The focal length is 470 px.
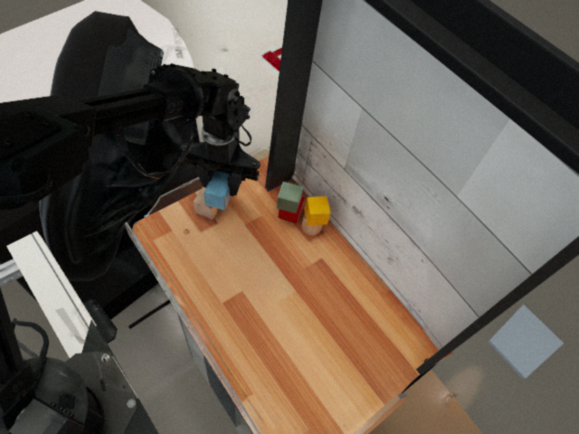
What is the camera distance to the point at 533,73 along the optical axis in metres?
0.32

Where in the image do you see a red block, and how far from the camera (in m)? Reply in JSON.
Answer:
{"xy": [292, 219], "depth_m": 0.678}

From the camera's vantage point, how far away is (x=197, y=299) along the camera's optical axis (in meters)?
0.61

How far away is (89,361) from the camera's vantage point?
0.54 meters

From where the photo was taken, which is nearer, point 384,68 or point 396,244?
point 384,68

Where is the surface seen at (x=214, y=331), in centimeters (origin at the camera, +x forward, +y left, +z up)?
(59.0, 9.5, -14.5)

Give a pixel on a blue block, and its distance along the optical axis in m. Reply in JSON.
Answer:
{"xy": [213, 199], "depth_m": 0.613}

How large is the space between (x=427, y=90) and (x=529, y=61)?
0.10 m

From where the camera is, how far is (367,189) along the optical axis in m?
0.57

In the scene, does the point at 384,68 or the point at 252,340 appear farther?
the point at 252,340

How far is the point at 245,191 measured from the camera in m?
0.71

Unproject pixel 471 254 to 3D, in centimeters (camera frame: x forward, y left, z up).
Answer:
(46.7, -18.3, -3.8)

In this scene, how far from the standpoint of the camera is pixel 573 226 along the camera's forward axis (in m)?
0.35

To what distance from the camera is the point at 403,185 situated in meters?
0.51

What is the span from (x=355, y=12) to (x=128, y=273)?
808 mm

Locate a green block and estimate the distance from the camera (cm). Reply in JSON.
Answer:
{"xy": [289, 198], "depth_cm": 63.8}

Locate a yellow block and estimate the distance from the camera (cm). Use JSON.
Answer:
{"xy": [317, 207], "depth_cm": 63.3}

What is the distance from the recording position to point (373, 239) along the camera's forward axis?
61.8cm

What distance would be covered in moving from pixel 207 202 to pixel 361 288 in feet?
0.79

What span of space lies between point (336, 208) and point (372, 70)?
0.24 m

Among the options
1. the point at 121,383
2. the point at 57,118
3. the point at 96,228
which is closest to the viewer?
the point at 57,118
